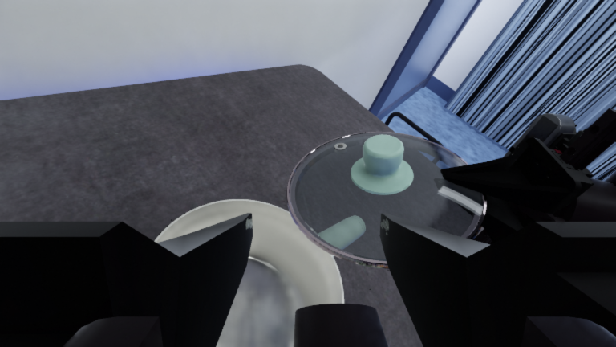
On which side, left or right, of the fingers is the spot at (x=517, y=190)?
Right

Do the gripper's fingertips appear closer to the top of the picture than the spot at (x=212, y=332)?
Yes

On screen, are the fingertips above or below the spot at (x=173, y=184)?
Below

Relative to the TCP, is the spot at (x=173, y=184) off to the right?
No

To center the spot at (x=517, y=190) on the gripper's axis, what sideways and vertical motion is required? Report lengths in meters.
0.150 meters right; 0.014 meters down

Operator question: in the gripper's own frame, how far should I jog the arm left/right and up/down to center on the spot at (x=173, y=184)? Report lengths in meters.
0.198 meters left; 0.070 meters down

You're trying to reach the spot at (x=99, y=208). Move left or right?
Left

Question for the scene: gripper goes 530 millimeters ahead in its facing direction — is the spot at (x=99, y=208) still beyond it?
No

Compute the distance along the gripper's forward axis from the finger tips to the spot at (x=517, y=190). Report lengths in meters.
0.098 meters

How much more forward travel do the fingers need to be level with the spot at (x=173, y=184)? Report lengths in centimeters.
31.4 centimeters

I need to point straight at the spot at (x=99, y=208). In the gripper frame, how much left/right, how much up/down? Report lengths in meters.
0.264 meters left; 0.083 meters down

